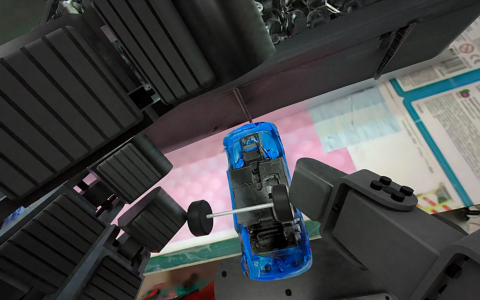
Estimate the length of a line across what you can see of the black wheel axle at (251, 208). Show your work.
True size: about 5.5 cm
Opposite edges: (187, 222), (289, 201)
Size in the image = sqrt((289 - 187)^2 + (222 - 201)^2) = 104 px
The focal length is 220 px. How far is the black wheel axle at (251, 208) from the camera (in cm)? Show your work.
Depth = focal length * true size / size in the image = 220 * 5.5 / 104 = 11.6 cm
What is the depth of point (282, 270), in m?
0.17
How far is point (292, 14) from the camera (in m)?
0.15
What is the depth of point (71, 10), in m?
0.20
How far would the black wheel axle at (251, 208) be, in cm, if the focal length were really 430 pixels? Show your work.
Depth = focal length * true size / size in the image = 430 * 5.5 / 104 = 22.7 cm
